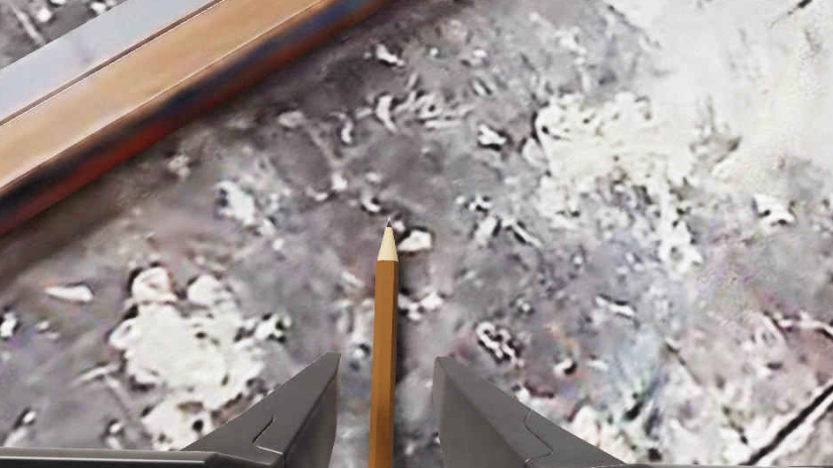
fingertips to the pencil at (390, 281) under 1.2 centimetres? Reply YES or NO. NO
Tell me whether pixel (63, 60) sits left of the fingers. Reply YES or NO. YES
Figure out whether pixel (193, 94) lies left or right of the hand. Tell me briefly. Left!
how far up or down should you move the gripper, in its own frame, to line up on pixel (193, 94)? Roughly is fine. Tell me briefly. It's 8 centimetres up.
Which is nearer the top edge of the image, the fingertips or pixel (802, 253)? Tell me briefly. Pixel (802, 253) is closer to the top edge than the fingertips.
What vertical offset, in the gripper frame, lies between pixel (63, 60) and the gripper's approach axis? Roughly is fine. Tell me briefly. You need 8 centimetres up.
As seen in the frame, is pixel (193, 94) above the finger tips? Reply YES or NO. YES.
